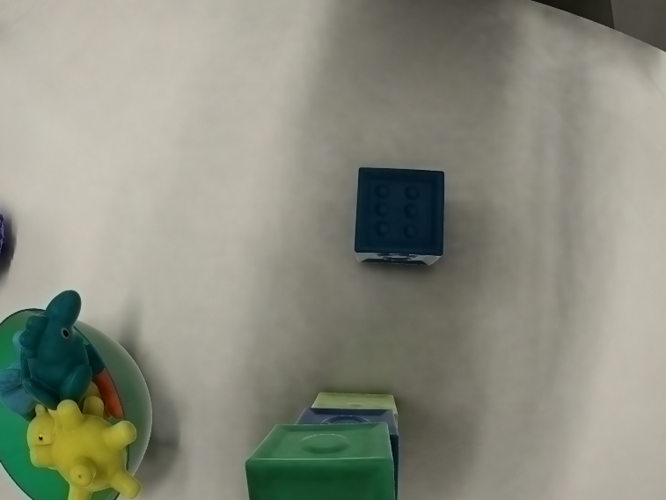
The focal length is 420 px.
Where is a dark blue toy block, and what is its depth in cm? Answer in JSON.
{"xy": [393, 222], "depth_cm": 25.2}
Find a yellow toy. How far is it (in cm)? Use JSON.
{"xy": [100, 444], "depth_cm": 19.4}
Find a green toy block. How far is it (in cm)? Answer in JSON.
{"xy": [291, 474], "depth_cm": 13.4}
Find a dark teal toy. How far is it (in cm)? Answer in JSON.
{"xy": [47, 347], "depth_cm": 18.8}
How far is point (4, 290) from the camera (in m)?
0.311
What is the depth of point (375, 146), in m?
0.312
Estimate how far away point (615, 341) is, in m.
0.289
